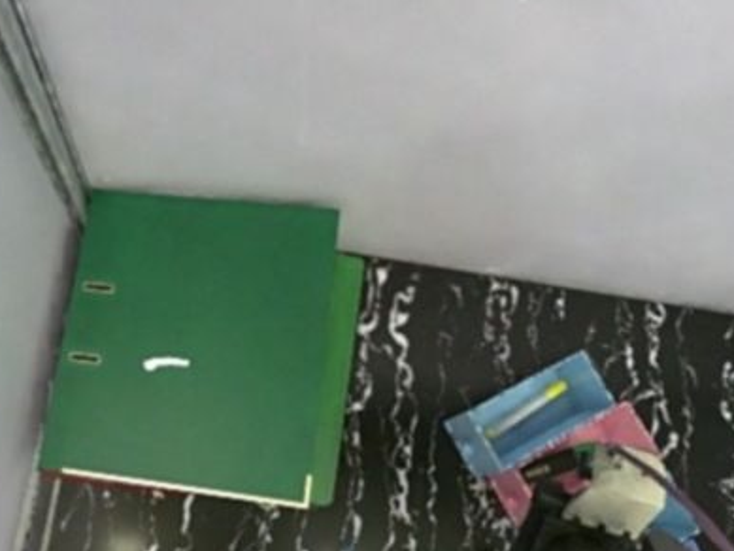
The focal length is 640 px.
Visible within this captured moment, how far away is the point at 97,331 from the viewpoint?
0.648m

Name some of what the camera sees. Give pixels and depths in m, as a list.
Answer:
- green ring binder [251, 310]: 0.664 m
- light blue container [559, 417]: 0.838 m

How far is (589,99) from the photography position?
0.540 m

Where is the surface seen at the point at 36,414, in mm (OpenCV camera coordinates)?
(-394, 167, 686)

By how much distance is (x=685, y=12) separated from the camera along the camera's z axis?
45.5cm

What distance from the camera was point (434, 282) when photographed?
33.79 inches

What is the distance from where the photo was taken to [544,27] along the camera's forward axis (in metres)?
0.468

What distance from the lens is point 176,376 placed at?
0.636 m

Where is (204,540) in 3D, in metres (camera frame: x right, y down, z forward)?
(-0.191, 0.308, 0.679)

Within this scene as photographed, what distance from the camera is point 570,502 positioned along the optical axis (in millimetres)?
551

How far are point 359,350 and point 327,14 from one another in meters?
0.439

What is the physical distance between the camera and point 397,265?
85.2 cm
